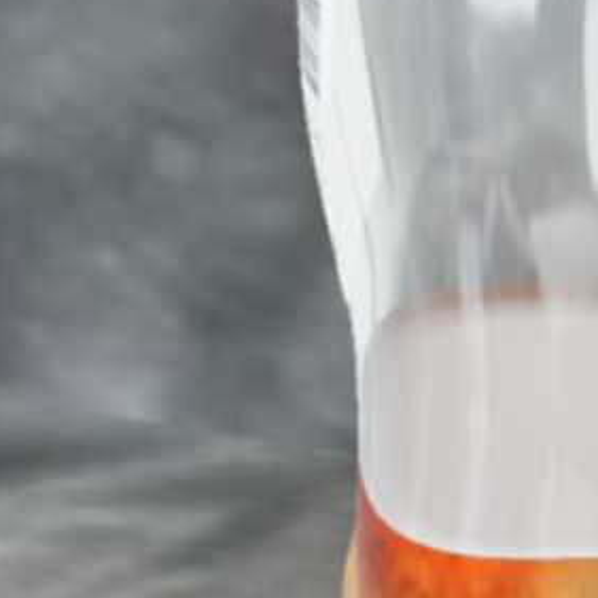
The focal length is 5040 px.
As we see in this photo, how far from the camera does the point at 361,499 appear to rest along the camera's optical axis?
21.82 inches

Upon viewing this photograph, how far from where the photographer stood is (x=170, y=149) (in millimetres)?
643

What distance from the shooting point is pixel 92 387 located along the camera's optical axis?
660 mm

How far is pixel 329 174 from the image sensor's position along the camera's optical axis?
0.532m

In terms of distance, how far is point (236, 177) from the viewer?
25.19 inches

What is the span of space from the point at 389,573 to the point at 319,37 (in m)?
0.059

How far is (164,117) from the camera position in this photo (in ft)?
2.105

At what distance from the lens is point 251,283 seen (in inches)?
25.35

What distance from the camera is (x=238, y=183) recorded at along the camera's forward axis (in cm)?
64.0

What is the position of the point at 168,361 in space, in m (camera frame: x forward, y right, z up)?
(0.654, -0.017, -0.008)

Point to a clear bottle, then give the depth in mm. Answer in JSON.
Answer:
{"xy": [575, 187], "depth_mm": 510}

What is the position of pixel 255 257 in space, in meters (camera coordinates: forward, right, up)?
(0.642, -0.006, 0.005)
